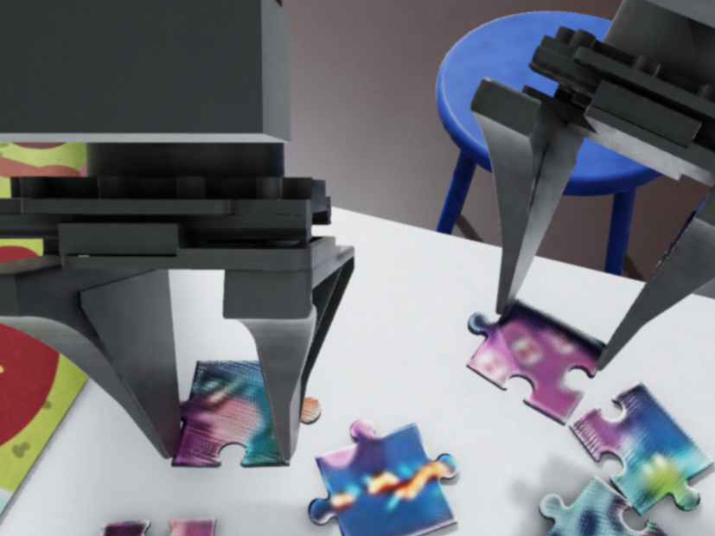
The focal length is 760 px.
the point at (x=247, y=462) z-depth ... 28.6 centimeters.
more remote of the point at (x=486, y=233) and the point at (x=431, y=259) ... The point at (x=486, y=233).
more distant: the point at (x=147, y=234) or the point at (x=654, y=319) ... The point at (x=654, y=319).
depth of the point at (x=35, y=189) ... 19.4 centimeters.
camera-to-point at (x=206, y=368) distance ... 31.4 centimeters.
distance the point at (x=486, y=233) to the point at (x=147, y=234) ... 121.3 centimeters.
estimated 3D distance, the point at (x=431, y=259) to the point at (x=654, y=319) ... 11.5 centimeters.
